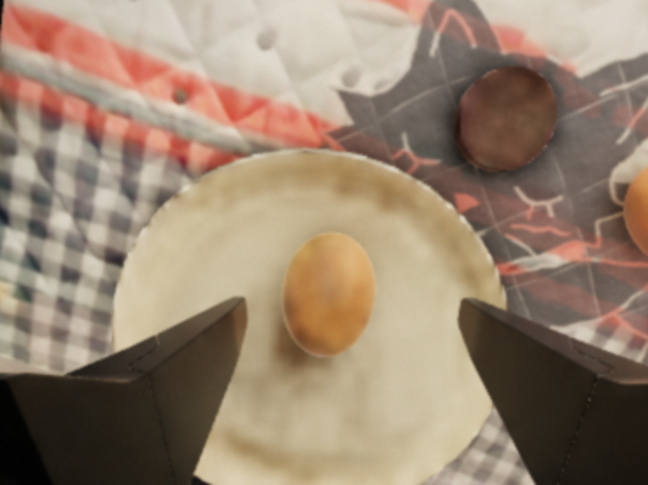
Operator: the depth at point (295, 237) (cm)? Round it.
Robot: 17 centimeters
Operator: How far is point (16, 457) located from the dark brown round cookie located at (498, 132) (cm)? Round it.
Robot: 18 centimeters
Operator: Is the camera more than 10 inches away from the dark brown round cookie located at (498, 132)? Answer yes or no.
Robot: no
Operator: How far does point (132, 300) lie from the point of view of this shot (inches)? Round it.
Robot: 6 inches
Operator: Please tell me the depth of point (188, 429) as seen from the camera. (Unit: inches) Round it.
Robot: 3 inches
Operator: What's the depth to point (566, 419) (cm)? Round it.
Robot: 6 centimeters
